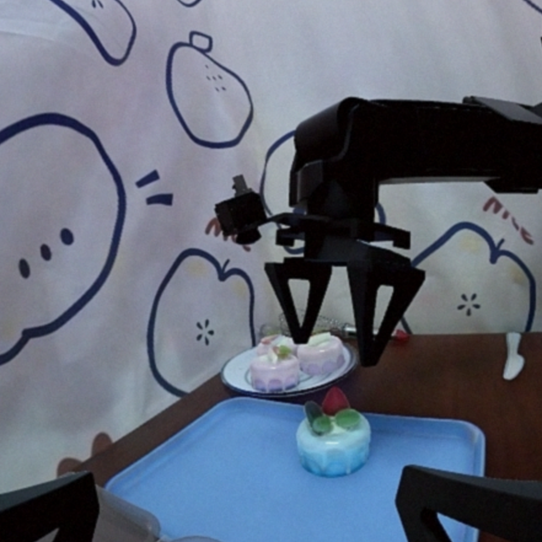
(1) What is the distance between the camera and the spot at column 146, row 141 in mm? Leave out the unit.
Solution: 442
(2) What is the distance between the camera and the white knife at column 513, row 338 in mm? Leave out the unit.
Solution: 460
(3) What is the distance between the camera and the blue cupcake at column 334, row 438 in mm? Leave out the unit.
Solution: 261
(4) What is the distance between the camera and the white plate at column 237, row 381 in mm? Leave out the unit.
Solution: 470
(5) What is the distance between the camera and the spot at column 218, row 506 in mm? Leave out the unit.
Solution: 235
